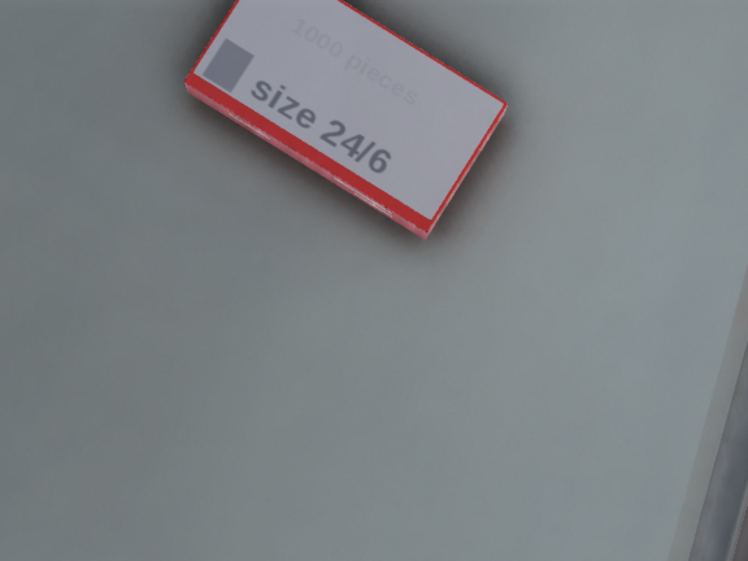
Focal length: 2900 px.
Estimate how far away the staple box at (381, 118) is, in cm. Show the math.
Physical size ~ 6.9 cm
Edges: (223, 20), (467, 171)
Size in pixels = sqrt((467 - 223)**2 + (171 - 20)**2) = 287 px
Distance from the camera = focal length * physical size / size in pixels = 2900 * 6.9 / 287 = 69.7 cm
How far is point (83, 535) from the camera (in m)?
0.700
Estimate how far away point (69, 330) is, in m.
0.705
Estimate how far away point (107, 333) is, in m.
0.705
